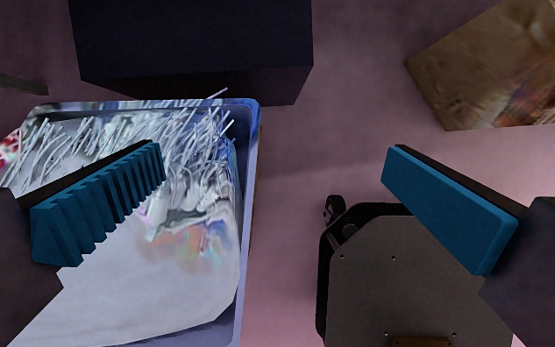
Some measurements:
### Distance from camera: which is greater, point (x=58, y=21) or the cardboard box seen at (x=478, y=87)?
point (x=58, y=21)

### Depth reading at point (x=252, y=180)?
18.3 inches

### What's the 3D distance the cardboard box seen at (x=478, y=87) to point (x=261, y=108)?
29.2 inches

